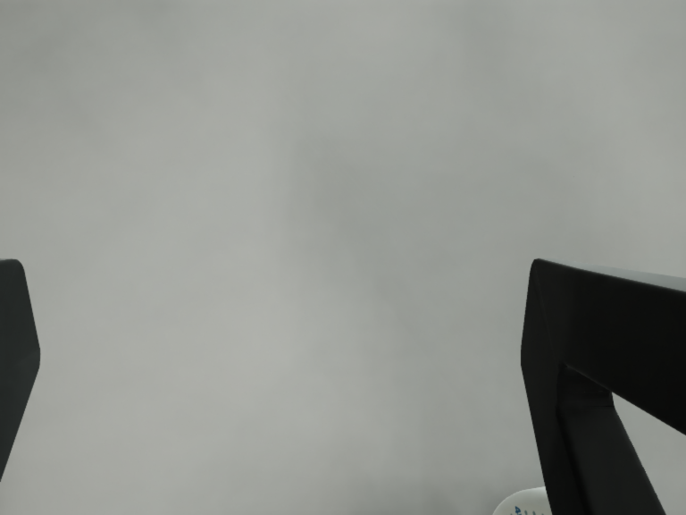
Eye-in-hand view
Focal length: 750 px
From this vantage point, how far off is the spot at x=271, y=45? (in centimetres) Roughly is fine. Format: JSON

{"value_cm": 32}

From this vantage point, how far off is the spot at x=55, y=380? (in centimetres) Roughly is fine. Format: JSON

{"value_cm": 27}

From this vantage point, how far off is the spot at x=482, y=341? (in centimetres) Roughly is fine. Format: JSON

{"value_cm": 27}

